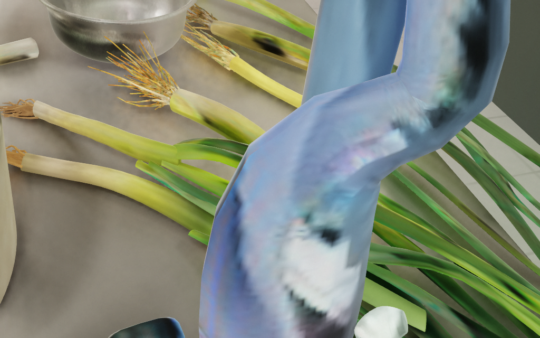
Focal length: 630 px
Of the green onion at x=206, y=115 and point x=253, y=25, the camera is closer to the green onion at x=206, y=115.
Point x=197, y=265 sits 481 millimeters from the camera.
The segment joining the green onion at x=206, y=115 and point x=253, y=25 has a length of 261 millimeters.
Point x=155, y=47 has a depth from the camera of 654 millimeters.
The estimated depth of point x=84, y=304 from the camera is 440 millimeters.
In camera coordinates, point x=210, y=76 has a depth of 688 millimeters.
Between point x=78, y=324 and point x=493, y=177, the one closer to the camera is point x=78, y=324.
